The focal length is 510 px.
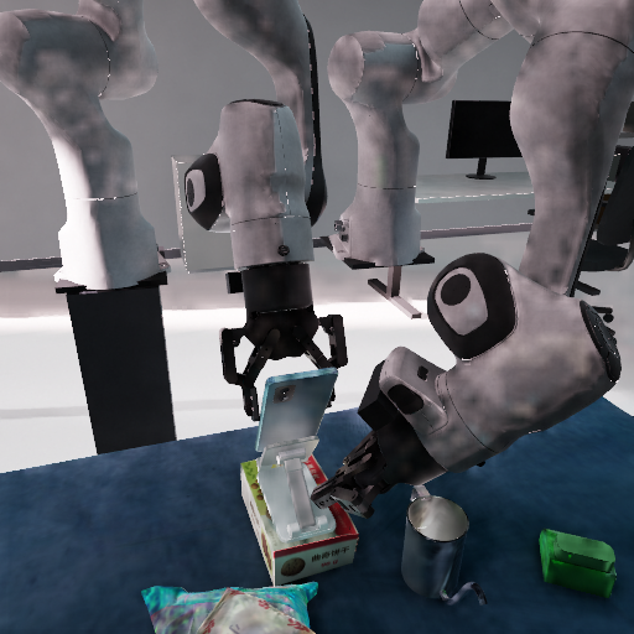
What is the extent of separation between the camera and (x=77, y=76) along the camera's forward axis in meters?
0.679

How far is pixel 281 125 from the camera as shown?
1.695ft

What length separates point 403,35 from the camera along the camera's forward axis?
32.96 inches

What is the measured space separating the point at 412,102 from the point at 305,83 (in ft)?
1.196

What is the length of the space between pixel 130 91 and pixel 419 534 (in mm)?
743

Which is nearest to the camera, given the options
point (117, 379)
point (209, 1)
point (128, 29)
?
point (209, 1)

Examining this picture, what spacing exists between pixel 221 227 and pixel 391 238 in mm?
422

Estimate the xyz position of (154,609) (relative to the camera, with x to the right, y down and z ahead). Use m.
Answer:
(-0.152, 0.274, 0.474)

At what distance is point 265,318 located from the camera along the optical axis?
54.5 cm

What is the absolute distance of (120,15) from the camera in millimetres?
686

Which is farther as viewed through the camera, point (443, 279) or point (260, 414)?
point (260, 414)

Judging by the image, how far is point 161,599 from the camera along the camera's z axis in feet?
1.580

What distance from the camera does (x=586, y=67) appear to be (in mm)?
457

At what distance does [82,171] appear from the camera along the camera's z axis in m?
0.749

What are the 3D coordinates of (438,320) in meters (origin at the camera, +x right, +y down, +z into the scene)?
(0.115, 0.003, 0.476)

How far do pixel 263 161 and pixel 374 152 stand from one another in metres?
0.429

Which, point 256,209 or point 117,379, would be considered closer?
point 256,209
